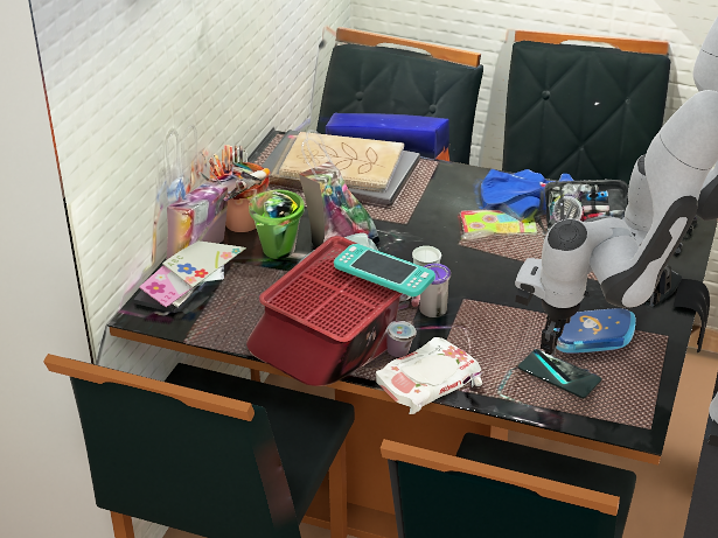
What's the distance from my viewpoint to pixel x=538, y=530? Around 7.5 ft
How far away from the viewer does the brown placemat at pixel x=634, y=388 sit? Around 8.5 ft
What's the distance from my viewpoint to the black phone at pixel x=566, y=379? Around 8.6 ft
